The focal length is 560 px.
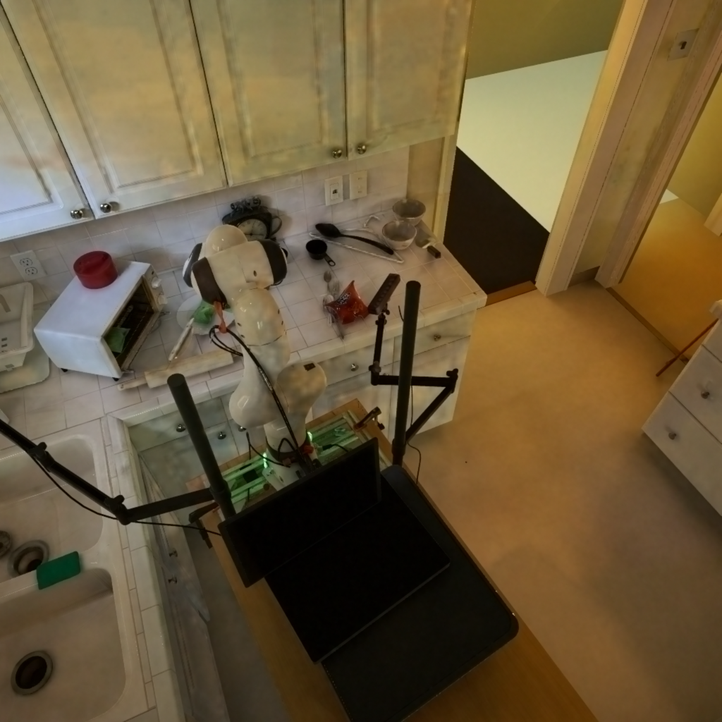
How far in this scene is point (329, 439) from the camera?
1.77 m

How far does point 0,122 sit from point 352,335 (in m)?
1.13

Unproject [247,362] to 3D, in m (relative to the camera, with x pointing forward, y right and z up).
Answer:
(1.295, -0.265, -0.002)

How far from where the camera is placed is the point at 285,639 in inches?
54.78

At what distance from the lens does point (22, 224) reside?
148.5 centimetres

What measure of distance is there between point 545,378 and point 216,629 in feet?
6.50

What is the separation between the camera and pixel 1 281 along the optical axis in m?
1.90

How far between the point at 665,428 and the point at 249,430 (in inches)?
71.98

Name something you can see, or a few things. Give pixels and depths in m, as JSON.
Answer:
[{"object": "cabinet door", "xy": [138, 63], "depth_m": 1.329}, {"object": "laptop", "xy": [362, 527], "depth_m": 1.330}, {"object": "drawer", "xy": [670, 416], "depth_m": 2.438}]

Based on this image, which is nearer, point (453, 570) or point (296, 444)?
point (453, 570)

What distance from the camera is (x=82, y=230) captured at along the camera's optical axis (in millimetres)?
1892

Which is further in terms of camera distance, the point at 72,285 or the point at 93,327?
the point at 72,285

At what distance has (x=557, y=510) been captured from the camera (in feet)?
8.15

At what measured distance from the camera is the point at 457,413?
2822 mm

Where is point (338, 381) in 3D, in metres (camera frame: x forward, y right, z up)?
(2.052, -0.085, -0.074)

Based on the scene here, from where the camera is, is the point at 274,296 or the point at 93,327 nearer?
the point at 93,327

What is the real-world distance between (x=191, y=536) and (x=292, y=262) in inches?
49.58

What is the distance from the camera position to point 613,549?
237.1 centimetres
